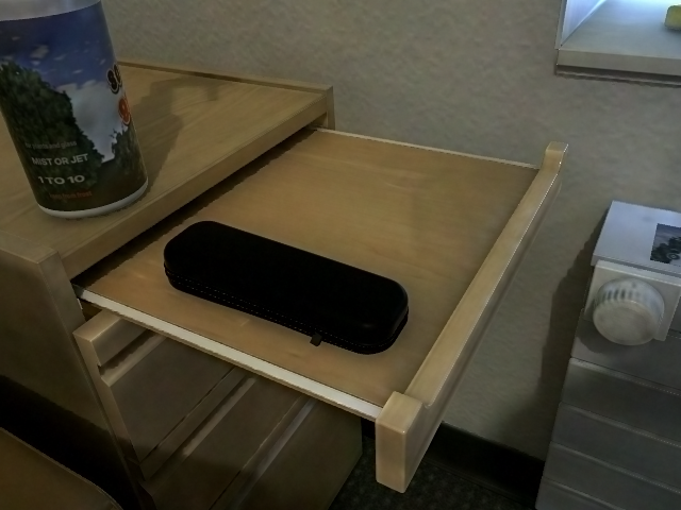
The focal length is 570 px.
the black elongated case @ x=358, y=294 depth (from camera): 36.5 cm
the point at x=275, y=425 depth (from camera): 69.1 cm
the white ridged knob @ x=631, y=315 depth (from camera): 53.8 cm
